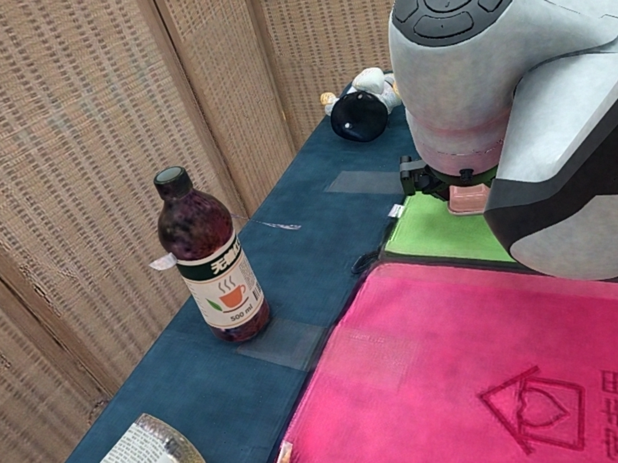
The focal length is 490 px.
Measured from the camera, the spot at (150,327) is 1120 mm away.
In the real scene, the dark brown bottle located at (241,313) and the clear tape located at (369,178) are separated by 298 mm, point to point.
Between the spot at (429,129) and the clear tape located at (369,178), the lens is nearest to the spot at (429,129).
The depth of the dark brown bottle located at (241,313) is 484 mm.
